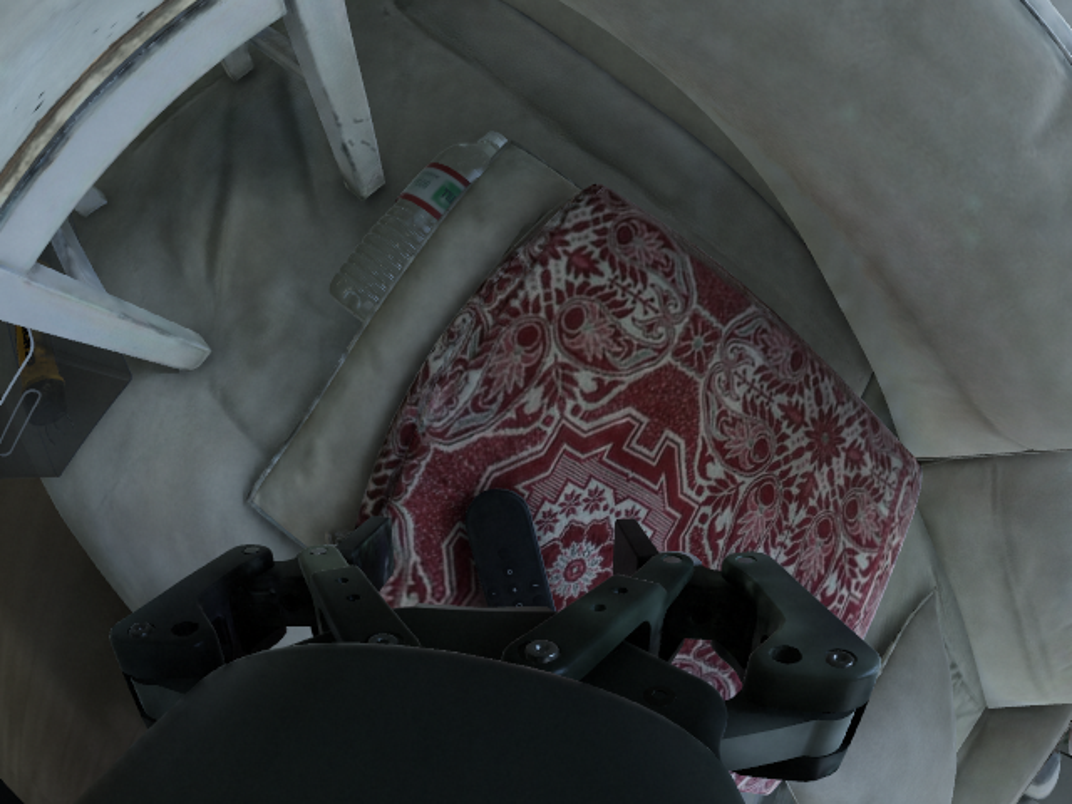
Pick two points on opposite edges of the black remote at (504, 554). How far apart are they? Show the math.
Real size: about 3.8 cm
Edges: (474, 562), (539, 545)
Size in pixels = sqrt((539 - 474)^2 + (562 - 545)^2) = 67 px
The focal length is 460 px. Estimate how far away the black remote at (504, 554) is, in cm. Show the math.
Depth = focal length * real size / size in pixels = 460 * 3.8 / 67 = 26.1 cm
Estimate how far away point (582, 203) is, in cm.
30.3
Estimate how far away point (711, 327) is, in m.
0.303
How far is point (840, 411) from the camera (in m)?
0.300
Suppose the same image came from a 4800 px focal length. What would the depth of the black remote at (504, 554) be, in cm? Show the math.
Depth = focal length * real size / size in pixels = 4800 * 3.8 / 67 = 272.2 cm
